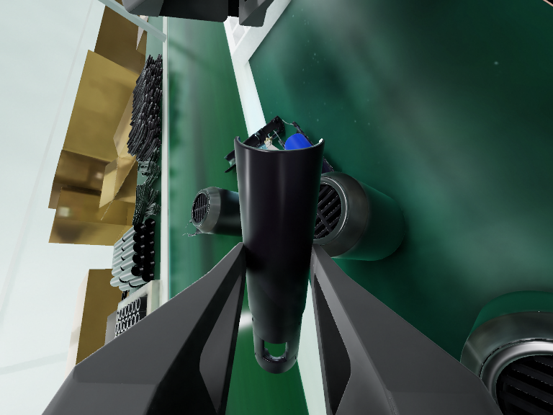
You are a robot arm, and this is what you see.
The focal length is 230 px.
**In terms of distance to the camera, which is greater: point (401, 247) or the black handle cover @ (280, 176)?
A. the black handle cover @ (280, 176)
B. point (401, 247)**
B

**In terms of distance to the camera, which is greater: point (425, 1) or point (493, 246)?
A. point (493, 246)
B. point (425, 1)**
B

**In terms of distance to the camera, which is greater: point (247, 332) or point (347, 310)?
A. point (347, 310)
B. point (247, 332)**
B

